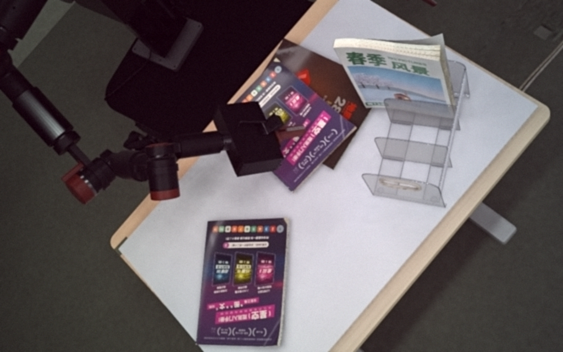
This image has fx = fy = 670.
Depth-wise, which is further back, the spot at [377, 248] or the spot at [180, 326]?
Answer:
The spot at [180, 326]
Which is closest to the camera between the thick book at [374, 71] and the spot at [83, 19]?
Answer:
The thick book at [374, 71]
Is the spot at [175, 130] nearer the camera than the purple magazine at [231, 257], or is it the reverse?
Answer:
The purple magazine at [231, 257]
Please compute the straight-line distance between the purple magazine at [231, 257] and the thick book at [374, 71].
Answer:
0.48 m
